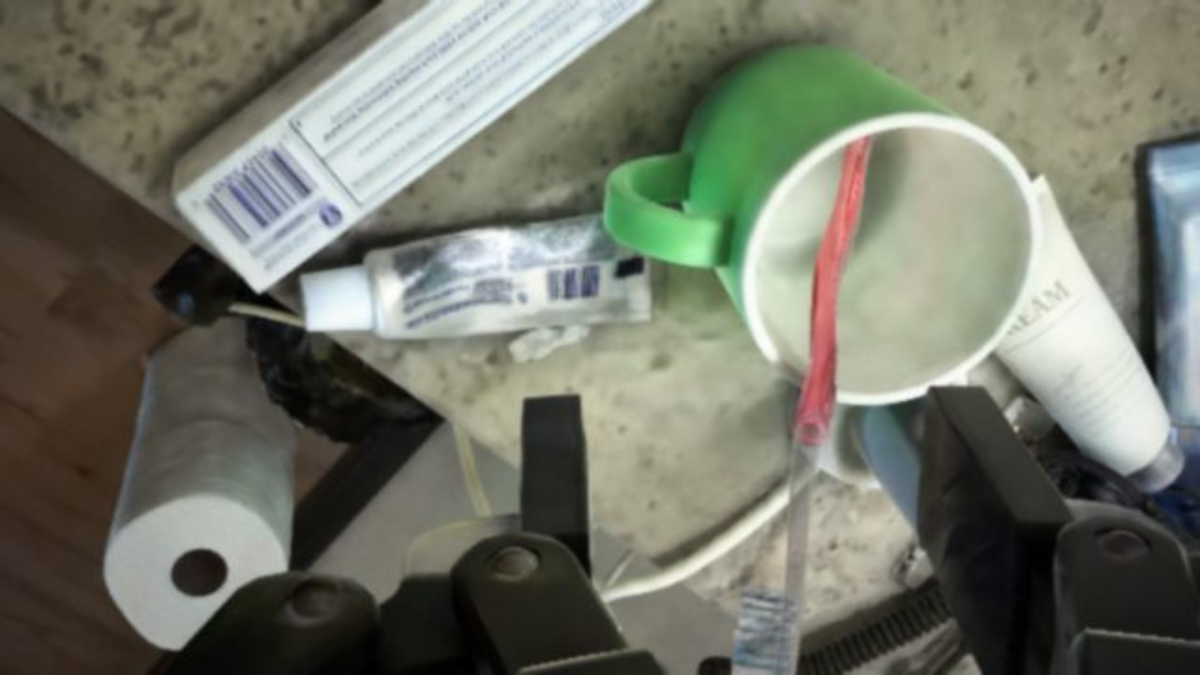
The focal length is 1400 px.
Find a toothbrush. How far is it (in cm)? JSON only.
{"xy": [780, 632], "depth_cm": 29.0}
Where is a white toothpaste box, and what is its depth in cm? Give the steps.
Position in the image: (340, 154)
Opposite edges: (354, 24), (449, 152)
Size in pixels = √((449 - 354)² + (152 - 24)²) = 159 px
Physical size ≈ 4.3 cm
Distance from the camera = focal length × physical size / size in pixels = 1400 × 4.3 / 159 = 37.9 cm
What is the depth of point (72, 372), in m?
1.30
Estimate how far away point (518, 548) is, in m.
0.13
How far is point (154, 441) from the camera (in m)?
1.09
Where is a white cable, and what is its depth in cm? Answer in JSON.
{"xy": [782, 495], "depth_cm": 45.9}
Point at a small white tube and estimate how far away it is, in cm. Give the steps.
Position in the image: (569, 259)
Opposite edges: (371, 288), (650, 264)
Size in pixels = √((650 - 371)² + (288 - 264)²) = 280 px
Physical size ≈ 8.5 cm
Distance from the camera = focal length × physical size / size in pixels = 1400 × 8.5 / 280 = 42.5 cm
